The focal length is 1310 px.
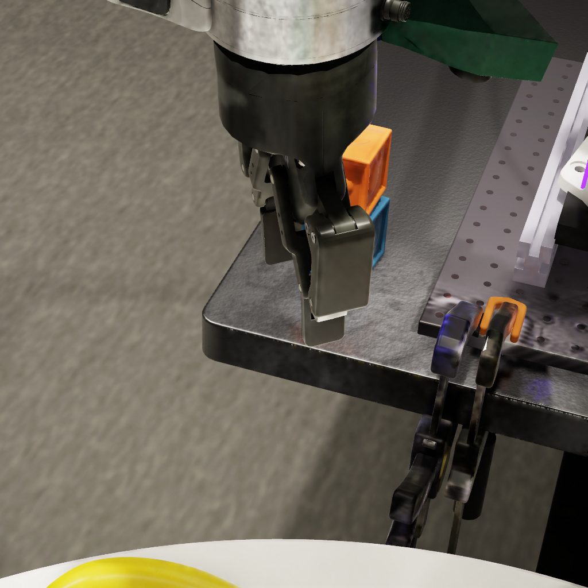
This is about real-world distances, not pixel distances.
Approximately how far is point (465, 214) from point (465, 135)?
148mm

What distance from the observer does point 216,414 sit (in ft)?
6.352

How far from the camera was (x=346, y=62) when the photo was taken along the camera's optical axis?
56.5 centimetres

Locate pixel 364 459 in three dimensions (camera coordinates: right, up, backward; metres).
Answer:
(0.102, -0.238, -1.881)

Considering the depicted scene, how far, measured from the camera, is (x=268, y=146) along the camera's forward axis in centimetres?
59.0

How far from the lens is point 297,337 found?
965 mm

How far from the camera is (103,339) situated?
80.71 inches

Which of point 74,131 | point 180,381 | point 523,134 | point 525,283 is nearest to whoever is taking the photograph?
point 525,283

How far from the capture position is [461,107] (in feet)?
4.082

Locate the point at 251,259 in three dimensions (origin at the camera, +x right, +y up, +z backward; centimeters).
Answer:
(-3.4, 2.7, -103.8)

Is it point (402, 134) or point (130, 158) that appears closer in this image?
point (402, 134)

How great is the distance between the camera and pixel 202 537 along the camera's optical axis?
1760mm

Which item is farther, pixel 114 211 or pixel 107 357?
pixel 114 211

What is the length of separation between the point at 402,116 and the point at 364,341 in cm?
33.3

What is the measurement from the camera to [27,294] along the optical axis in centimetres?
212.4

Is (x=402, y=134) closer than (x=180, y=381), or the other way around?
(x=402, y=134)

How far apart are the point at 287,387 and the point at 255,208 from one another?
1.493 ft

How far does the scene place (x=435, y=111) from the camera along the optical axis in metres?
1.235

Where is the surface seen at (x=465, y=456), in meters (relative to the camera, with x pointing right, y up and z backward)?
(0.124, -0.117, -0.940)

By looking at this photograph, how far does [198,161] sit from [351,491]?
83.4 centimetres

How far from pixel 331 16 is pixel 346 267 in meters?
0.120

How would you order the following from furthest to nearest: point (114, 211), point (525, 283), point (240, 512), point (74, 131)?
point (74, 131)
point (114, 211)
point (240, 512)
point (525, 283)

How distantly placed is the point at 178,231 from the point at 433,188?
118.3cm
